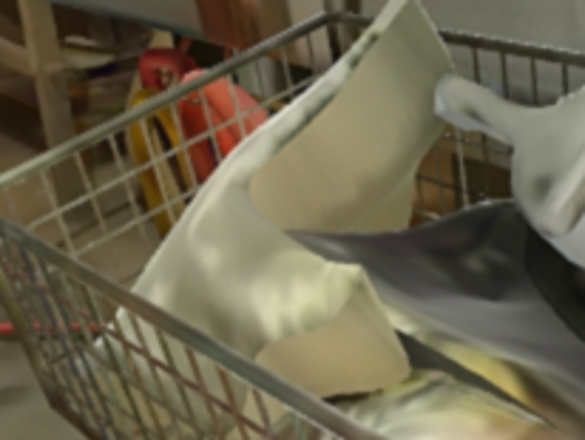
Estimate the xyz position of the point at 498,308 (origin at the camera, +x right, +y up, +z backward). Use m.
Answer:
(0.049, -0.021, -0.226)

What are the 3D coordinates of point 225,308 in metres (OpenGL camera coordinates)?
(-0.014, -0.019, -0.219)

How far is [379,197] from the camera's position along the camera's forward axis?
252 mm

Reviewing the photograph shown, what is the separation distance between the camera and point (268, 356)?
211 mm

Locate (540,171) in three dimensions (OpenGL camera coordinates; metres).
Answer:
(0.061, 0.012, -0.231)

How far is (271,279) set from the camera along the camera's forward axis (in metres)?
0.213

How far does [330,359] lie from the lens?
0.672 feet

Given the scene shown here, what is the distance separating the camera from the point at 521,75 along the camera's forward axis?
269 millimetres

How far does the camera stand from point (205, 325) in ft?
0.726

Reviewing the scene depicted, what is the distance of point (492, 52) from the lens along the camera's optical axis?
0.902 ft

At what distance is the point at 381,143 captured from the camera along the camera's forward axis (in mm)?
250

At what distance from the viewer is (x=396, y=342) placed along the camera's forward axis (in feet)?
0.642
